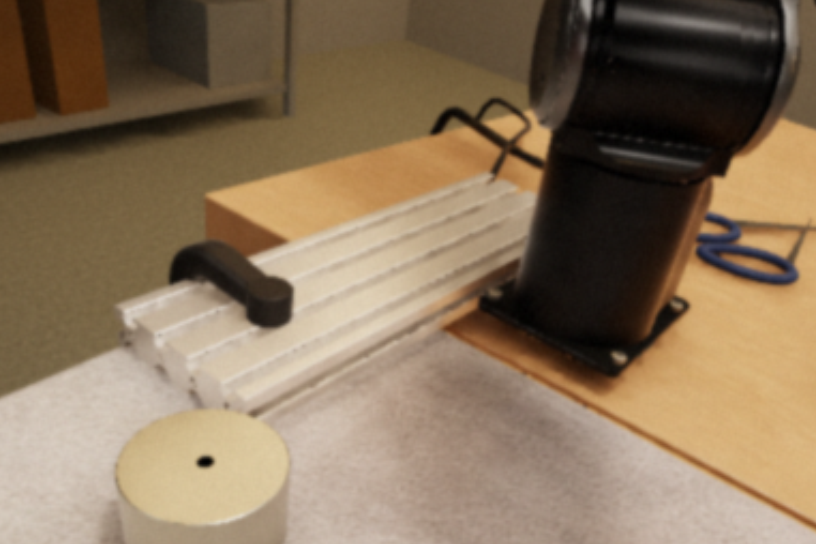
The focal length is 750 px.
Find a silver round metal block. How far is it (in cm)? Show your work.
Position in the image: (202, 493)
Edges: (118, 500), (289, 500)
Apparent span = 289 − 118 = 171 px
Actual span ≈ 4.8 cm
Depth = focal length × actual span / apparent span = 750 × 4.8 / 171 = 21.1 cm
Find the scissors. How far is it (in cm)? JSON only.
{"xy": [707, 251], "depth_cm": 48.2}
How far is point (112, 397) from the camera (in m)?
0.286
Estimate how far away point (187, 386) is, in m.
0.293
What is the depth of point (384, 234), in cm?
39.1
